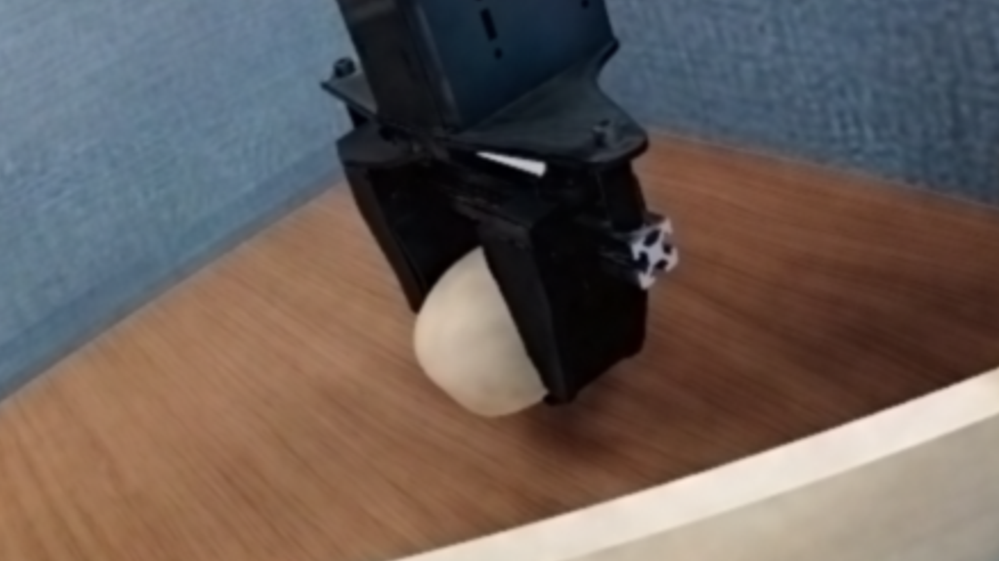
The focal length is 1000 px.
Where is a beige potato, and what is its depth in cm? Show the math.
Pixel: (493, 379)
Edge pixels: (439, 280), (500, 414)
Span in the image = sqrt((500 - 439)^2 + (414 - 280)^2) = 147 px
Actual span: about 3.3 cm
Distance = focal length * actual span / span in the image = 1000 * 3.3 / 147 = 22.4 cm
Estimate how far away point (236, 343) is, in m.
0.317
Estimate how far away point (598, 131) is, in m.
0.164
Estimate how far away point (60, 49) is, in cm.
42.8
